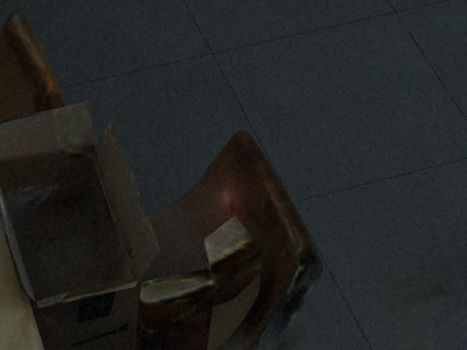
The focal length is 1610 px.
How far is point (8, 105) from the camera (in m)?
3.488
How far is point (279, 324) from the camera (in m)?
3.108
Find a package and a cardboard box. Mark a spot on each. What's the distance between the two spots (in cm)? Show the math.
Package: at (158, 340), depth: about 307.7 cm
Cardboard box: at (65, 203), depth: about 329.7 cm
Difference in the image plane: about 31.7 cm
Depth difference = 329.7 - 307.7 = 22.0 cm
Distance = sqrt(difference in the image plane^2 + depth difference^2) = sqrt(31.7^2 + 22.0^2) = 38.6 cm
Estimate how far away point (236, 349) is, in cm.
318.2
